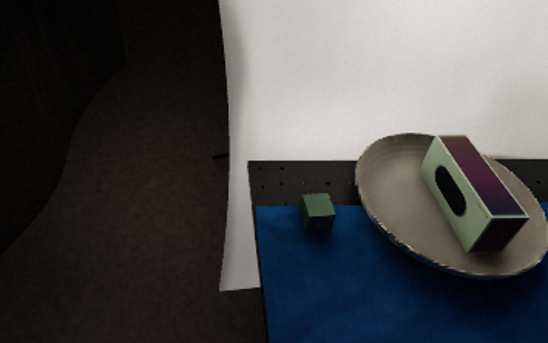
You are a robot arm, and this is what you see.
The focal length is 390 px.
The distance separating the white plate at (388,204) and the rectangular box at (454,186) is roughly 0.07 meters.
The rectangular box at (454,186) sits 0.49 meters from the camera.
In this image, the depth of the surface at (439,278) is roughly 0.47 meters.
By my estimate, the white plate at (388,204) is 0.52 meters from the camera.
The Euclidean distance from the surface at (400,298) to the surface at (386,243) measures 0.06 meters.
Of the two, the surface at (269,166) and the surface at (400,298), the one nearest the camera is the surface at (400,298).
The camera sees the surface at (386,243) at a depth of 0.49 meters.
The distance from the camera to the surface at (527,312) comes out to 0.46 meters.
